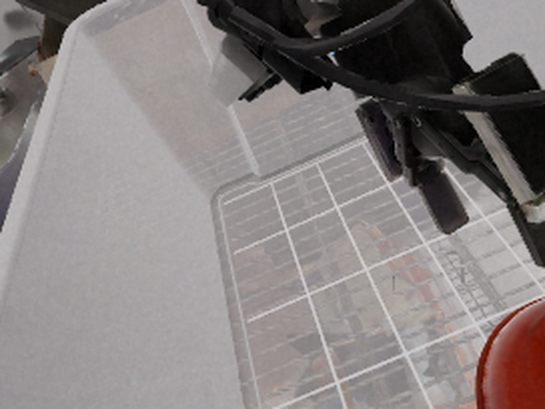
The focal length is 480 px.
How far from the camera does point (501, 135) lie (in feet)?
0.650

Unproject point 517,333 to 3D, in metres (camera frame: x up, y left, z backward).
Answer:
(-0.081, -0.164, -0.327)

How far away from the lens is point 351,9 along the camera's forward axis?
227mm

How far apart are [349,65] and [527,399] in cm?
22.6

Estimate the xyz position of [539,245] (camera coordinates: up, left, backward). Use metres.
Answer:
(-0.017, -0.130, -0.232)

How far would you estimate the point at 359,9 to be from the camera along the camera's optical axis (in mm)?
224

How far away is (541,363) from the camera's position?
0.302 meters

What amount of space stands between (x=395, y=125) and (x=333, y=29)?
0.235 feet

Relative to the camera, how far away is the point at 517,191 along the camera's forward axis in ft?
0.673

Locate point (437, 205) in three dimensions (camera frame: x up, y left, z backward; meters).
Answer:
(0.004, -0.112, -0.321)

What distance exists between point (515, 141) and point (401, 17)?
92 mm

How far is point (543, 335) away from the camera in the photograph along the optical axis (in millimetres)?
311

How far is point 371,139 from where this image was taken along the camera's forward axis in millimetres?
328

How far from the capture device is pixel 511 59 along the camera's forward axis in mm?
197

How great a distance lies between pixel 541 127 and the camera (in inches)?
7.82

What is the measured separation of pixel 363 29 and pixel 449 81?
4.15 inches
